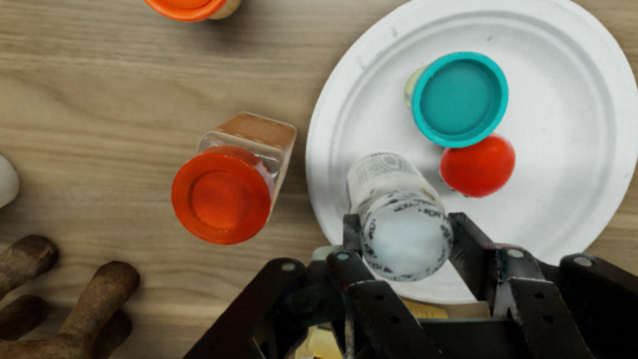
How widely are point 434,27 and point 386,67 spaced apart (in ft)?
0.119

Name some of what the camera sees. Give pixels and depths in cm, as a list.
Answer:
- red toy (459, 169): 21.9 cm

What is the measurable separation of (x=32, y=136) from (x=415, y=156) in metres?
0.276

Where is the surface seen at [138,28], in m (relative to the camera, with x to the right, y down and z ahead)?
(-0.118, -0.099, 0.237)

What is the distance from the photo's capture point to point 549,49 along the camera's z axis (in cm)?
22.3

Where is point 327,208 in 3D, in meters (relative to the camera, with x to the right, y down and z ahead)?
(0.006, 0.020, 0.249)

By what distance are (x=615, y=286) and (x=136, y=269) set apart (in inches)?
12.01

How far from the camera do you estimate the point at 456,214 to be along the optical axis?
0.158 m

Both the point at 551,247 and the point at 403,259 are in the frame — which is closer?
the point at 403,259

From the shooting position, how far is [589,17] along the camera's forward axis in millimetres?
208

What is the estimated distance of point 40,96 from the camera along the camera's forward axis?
9.92 inches

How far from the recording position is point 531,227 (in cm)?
26.9

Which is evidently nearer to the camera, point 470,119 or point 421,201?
point 421,201

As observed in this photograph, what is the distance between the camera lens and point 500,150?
0.207 metres

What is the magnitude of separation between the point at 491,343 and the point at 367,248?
72 mm

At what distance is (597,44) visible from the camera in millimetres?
211

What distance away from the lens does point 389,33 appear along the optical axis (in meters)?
0.213

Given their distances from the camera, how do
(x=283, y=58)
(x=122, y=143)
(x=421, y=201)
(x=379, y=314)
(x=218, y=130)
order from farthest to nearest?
(x=122, y=143)
(x=283, y=58)
(x=218, y=130)
(x=421, y=201)
(x=379, y=314)
